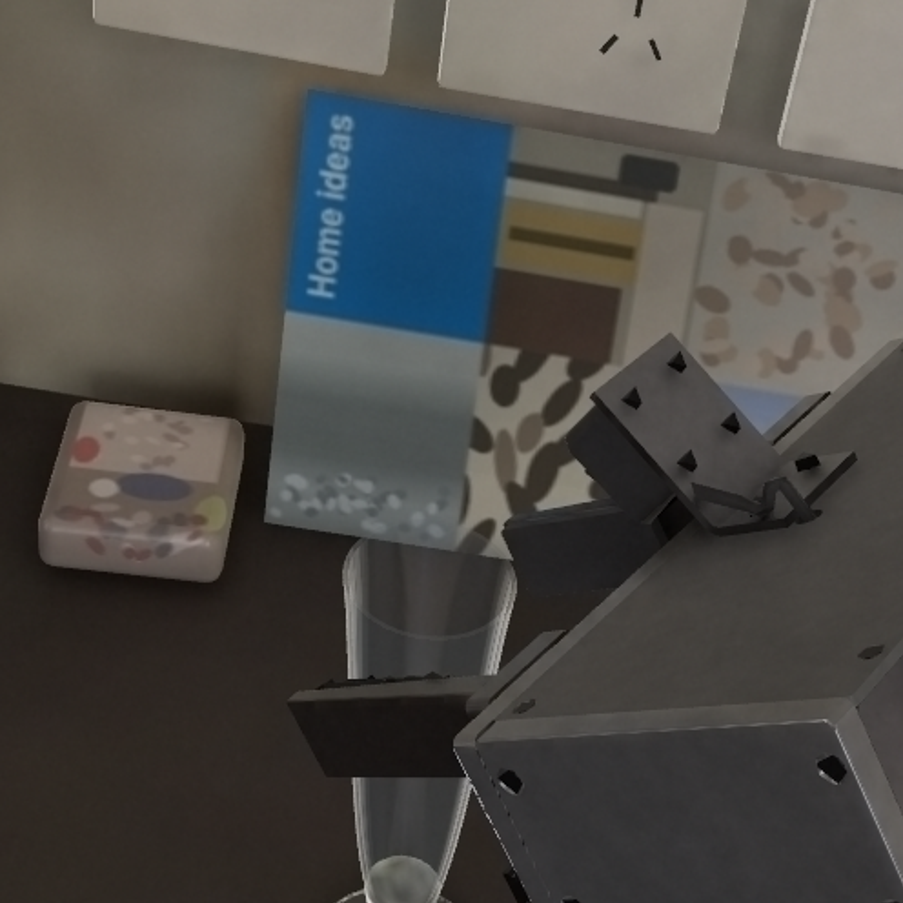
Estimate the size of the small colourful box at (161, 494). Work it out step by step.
Actual span ~ 5.4 cm
Edge pixels: (51, 481), (234, 503)
Span in the image = sqrt((234 - 51)**2 + (503 - 481)**2) = 184 px
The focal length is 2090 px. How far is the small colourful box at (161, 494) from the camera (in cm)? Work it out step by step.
Distance = focal length * actual span / span in the image = 2090 * 5.4 / 184 = 61.3 cm
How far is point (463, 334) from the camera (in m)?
0.640
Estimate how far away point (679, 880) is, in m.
0.341
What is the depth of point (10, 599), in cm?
61.7
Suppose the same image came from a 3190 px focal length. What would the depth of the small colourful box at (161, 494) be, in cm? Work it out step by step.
Distance = focal length * actual span / span in the image = 3190 * 5.4 / 184 = 93.6 cm
